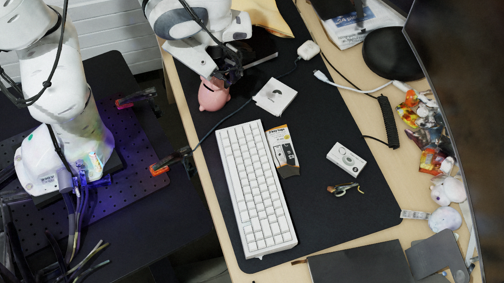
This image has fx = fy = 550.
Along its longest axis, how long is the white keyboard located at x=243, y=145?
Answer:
roughly 0.32 m
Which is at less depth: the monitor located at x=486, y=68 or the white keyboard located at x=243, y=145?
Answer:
the monitor
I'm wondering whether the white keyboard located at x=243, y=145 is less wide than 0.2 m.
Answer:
yes
